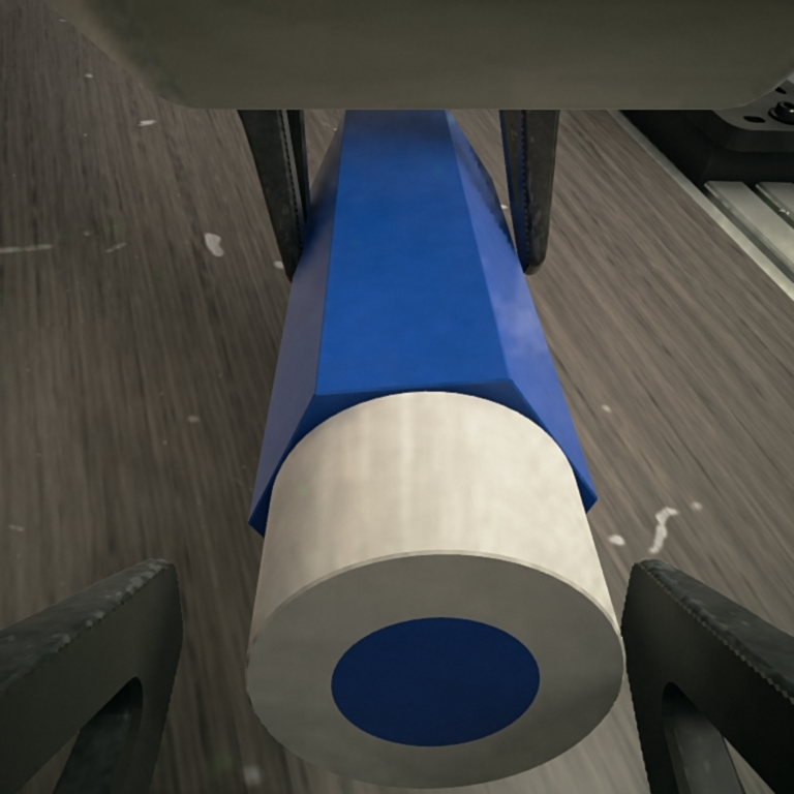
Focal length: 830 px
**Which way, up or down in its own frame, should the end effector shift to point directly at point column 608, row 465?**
down

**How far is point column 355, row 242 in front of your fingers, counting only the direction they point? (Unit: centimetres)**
4.1 cm

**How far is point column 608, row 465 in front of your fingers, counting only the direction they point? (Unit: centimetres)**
11.3 cm

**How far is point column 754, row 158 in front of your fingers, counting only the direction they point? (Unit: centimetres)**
30.1 cm

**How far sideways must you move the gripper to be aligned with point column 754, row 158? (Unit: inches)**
6.4 in to the right

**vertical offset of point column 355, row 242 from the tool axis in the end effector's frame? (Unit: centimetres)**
3.9 cm up

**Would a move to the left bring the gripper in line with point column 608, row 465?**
no

